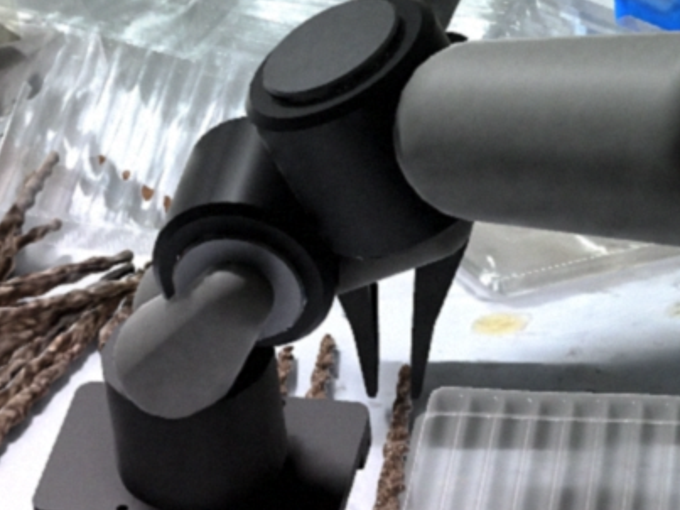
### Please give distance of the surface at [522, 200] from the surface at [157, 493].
8.3 inches.

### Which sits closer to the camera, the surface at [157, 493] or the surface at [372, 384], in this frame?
The surface at [157, 493].

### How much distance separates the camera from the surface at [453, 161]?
41.6 inches.

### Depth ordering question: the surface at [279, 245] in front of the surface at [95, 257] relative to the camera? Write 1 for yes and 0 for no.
1

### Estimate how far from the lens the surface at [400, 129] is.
42.2 inches.

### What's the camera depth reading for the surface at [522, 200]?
41.0 inches.

